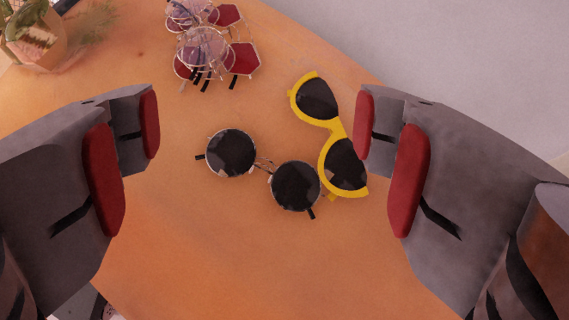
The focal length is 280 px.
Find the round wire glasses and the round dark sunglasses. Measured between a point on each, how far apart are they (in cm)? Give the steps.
Round wire glasses: pixel (206, 43), depth: about 25.2 cm
Round dark sunglasses: pixel (285, 185), depth: about 26.1 cm
Offset in the image plane: about 16.0 cm
Depth offset = 26.1 - 25.2 = 0.9 cm
Distance = sqrt(offset in the image plane^2 + depth offset^2) = sqrt(16.0^2 + 0.9^2) = 16.0 cm
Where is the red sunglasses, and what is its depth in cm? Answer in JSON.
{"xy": [245, 55], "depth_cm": 28.9}
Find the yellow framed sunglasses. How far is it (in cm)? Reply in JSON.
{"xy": [335, 173], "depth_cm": 26.1}
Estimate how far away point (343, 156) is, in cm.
26.0
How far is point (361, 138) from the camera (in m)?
0.122
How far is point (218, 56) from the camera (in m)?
0.252
